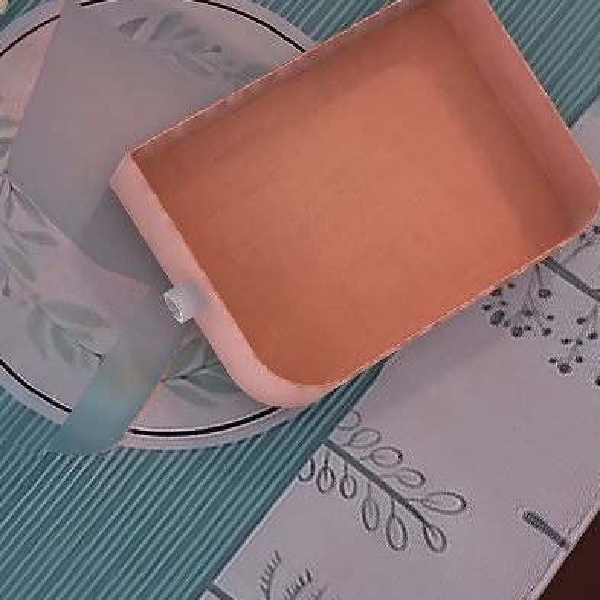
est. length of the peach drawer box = 20 cm
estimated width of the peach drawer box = 14 cm
